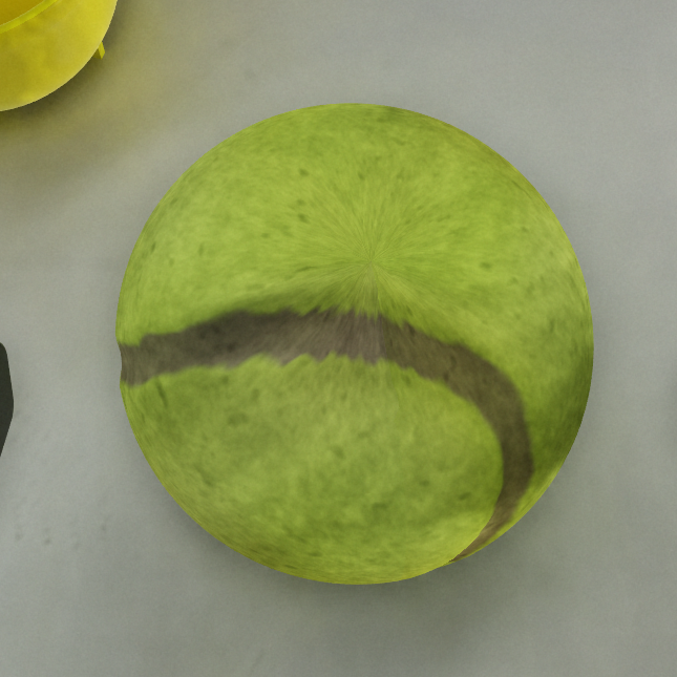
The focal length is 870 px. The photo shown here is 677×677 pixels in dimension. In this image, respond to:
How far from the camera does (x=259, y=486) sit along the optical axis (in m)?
0.094

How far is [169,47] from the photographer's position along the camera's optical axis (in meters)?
0.166

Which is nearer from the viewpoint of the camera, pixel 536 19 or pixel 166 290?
pixel 166 290

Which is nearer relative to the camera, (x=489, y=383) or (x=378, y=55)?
(x=489, y=383)

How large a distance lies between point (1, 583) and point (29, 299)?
4.9cm

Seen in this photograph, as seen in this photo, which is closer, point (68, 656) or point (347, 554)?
point (347, 554)

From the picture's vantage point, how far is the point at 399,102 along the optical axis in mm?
166

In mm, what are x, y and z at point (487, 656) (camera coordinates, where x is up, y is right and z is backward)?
(-51, 24, -141)

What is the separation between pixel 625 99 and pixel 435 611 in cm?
10.1

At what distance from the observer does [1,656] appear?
0.136 meters

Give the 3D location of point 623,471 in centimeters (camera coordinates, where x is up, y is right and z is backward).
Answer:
(-2.3, 4.8, -15.0)

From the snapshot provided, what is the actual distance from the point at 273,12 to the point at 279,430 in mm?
107

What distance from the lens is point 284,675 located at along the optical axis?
138 mm

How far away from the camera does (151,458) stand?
10.6 centimetres

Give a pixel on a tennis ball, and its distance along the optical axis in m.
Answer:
(448,365), 0.091 m

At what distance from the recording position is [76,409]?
0.483 feet

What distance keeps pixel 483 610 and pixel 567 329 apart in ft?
0.205

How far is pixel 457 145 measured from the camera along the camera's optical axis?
10.2cm
